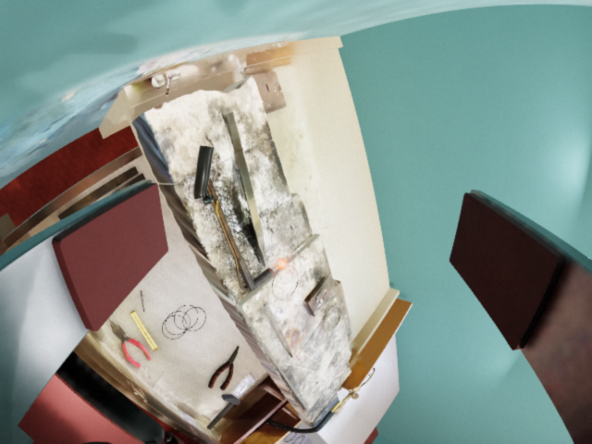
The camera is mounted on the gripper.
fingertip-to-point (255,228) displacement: left 8 centimeters, then down 13 centimeters, then forward 30 centimeters
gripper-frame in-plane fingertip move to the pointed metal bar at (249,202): left 9 centimeters, then down 9 centimeters
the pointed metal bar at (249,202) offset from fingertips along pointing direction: 30 centimeters
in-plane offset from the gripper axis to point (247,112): left 9 centimeters, then up 3 centimeters
